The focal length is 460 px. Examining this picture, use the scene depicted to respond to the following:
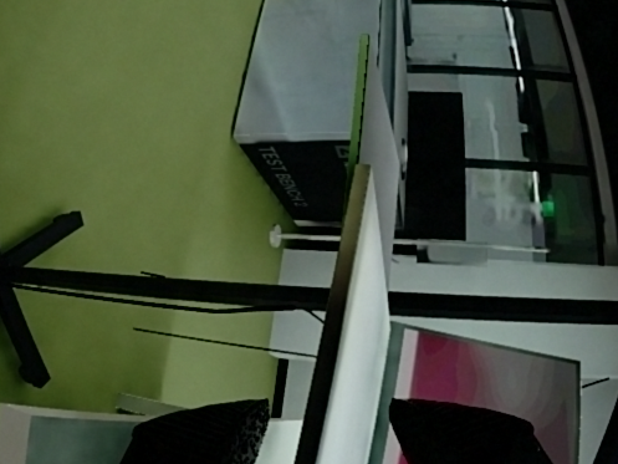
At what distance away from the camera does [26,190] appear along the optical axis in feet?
3.236

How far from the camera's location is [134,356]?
4.751 ft

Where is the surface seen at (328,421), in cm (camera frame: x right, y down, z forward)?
(1.0, 9.1, 21.0)

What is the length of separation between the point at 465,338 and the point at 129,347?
48.45 inches

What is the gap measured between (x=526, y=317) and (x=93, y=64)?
1.262 metres

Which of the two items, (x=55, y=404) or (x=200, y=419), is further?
(x=55, y=404)

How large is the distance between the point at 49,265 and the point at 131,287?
1.728 ft

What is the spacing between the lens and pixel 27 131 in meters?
0.975

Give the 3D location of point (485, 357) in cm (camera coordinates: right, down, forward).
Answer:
(20.2, 14.1, 48.9)

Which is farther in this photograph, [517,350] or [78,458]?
[517,350]

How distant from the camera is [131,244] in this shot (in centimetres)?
143.4

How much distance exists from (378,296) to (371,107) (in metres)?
0.147

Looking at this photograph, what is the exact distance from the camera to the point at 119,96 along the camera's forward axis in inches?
52.33

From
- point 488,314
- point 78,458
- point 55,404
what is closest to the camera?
point 78,458

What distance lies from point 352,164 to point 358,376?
0.138 m

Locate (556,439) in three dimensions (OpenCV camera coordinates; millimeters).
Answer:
(282, 232, 436)

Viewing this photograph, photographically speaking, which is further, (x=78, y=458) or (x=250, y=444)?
(x=78, y=458)

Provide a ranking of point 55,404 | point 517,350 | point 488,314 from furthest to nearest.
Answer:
point 55,404 > point 488,314 > point 517,350

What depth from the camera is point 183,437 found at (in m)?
0.103

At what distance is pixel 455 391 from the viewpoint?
1.525 ft

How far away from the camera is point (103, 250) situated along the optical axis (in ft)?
4.252

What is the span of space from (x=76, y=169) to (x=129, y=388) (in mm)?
740

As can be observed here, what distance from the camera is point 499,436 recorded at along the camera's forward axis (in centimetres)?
10.1
